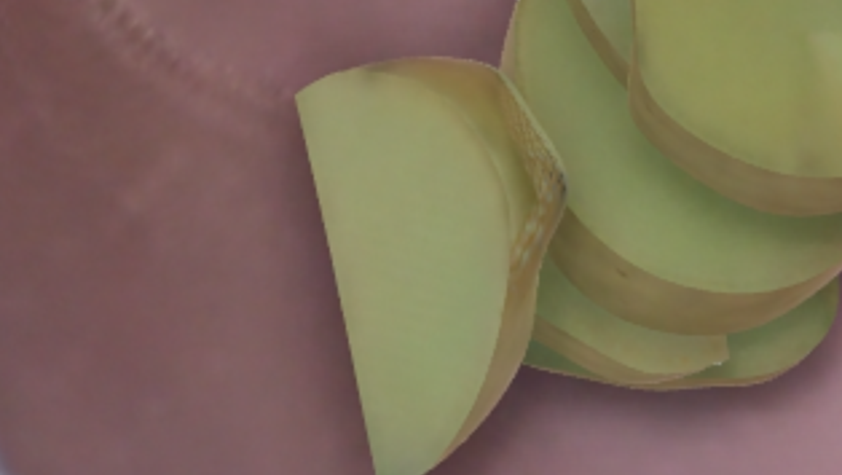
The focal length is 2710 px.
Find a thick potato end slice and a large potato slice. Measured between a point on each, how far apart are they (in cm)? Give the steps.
Thick potato end slice: at (451, 205), depth: about 29.8 cm
Large potato slice: at (728, 28), depth: about 30.1 cm
Difference in the image plane: about 3.7 cm
Depth difference = 30.1 - 29.8 = 0.3 cm
Distance = sqrt(difference in the image plane^2 + depth difference^2) = sqrt(3.7^2 + 0.3^2) = 3.7 cm
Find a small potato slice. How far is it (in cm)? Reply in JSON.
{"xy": [631, 355], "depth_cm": 30.6}
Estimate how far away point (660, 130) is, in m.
0.297
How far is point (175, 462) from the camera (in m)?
0.291
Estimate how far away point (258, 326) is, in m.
0.311
